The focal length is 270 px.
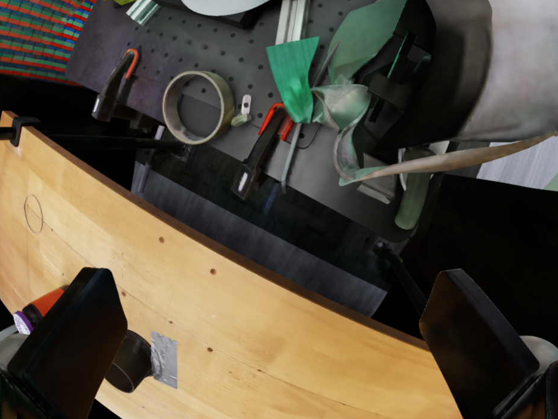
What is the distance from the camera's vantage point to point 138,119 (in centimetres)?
36.5

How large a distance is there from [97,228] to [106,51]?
27.8 cm

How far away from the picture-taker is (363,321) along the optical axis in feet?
1.024

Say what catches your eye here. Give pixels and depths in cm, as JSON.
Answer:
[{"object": "black round holder", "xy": [123, 377], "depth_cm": 35.3}, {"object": "handle", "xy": [411, 205], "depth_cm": 25.7}]

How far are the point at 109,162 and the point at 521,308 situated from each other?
4.841 ft

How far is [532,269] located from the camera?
0.398 metres

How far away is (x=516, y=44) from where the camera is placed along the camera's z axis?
6.6 cm

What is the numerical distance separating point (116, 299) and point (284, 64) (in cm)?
24.5

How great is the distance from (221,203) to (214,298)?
3.019ft

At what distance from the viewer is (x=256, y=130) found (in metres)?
0.297

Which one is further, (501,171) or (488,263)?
(501,171)

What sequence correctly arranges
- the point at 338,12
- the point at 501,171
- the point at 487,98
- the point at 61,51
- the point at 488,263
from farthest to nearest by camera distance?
the point at 501,171 → the point at 61,51 → the point at 488,263 → the point at 338,12 → the point at 487,98

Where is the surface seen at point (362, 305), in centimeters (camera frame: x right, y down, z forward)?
(40.4, 45.6, 119.7)

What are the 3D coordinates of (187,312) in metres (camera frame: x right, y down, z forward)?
(-0.126, 0.143, 0.341)

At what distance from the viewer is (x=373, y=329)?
30.2 centimetres

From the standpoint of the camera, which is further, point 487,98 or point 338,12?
point 338,12

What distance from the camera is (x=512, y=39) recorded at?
0.216 ft

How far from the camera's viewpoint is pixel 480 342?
40 mm
